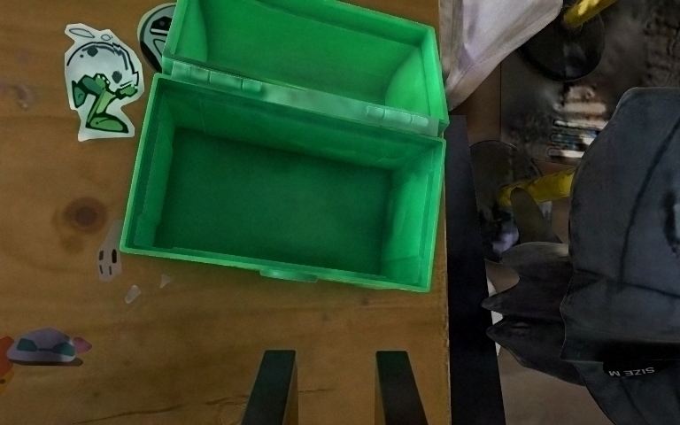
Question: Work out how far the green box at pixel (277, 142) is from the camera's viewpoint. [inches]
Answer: Estimated at 10.2 inches.

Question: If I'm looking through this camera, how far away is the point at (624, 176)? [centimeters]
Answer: It's roughly 43.1 centimeters from the lens.

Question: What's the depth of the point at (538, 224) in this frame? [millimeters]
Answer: Roughly 1054 millimeters from the viewpoint.

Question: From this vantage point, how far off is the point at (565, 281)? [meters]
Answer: The camera is 0.694 meters from the point at (565, 281).

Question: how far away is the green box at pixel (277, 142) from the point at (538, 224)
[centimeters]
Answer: Looks like 92.9 centimeters.

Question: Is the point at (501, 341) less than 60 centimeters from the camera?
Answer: no

